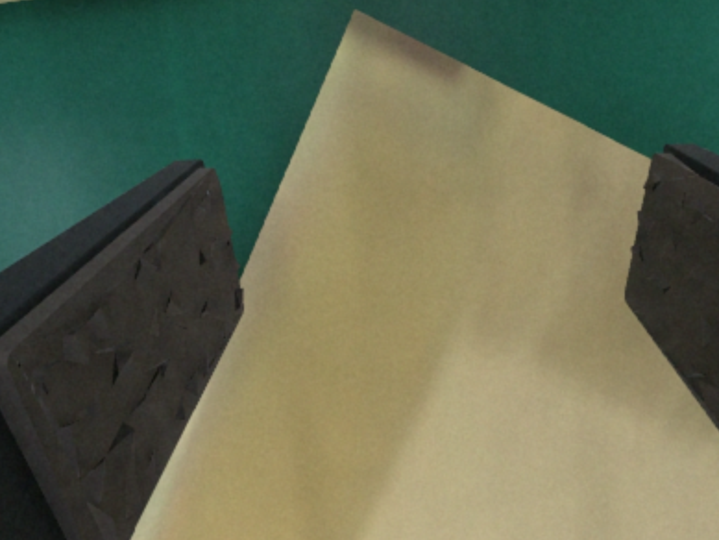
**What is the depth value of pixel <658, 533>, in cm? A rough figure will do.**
13 cm

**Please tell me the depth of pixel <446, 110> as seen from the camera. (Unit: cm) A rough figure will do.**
11 cm

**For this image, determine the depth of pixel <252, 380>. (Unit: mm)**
127 mm

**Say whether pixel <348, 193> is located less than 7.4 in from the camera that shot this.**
Yes

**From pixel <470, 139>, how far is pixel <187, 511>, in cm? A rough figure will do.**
12 cm

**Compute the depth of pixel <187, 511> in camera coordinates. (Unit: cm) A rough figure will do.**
14 cm

